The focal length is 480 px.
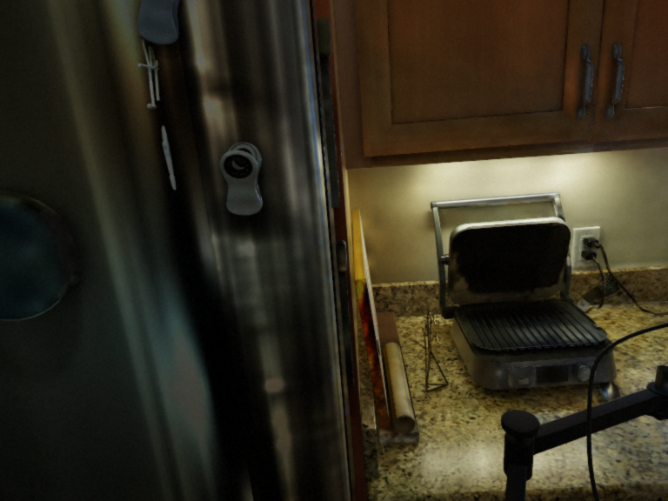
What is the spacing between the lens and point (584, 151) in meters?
0.94

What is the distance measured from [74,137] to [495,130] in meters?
0.71

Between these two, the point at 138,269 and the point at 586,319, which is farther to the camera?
the point at 586,319

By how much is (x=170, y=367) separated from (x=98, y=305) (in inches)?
4.00

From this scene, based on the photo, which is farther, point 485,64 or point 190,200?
point 485,64

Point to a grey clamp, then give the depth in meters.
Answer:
(237,199), 0.460 meters

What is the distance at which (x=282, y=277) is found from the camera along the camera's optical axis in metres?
0.51

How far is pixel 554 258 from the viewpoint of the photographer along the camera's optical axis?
1179 mm

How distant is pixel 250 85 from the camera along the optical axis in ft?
1.48

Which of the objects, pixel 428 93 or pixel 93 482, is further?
pixel 428 93

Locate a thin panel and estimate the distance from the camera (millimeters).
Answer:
[374, 354], 849 millimeters

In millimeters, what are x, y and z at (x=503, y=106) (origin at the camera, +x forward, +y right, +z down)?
(896, 314, -268)

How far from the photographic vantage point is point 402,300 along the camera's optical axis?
1.35m

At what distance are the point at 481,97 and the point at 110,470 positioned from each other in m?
0.83

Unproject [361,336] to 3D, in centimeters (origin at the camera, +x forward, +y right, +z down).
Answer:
(108.2, 6.2, 19.2)

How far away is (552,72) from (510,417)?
64.8 cm

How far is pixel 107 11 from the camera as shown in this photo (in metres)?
0.42

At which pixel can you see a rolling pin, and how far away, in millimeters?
[396, 382], 969 millimeters

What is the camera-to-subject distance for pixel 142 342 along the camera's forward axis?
525 mm

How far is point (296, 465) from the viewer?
58.8cm
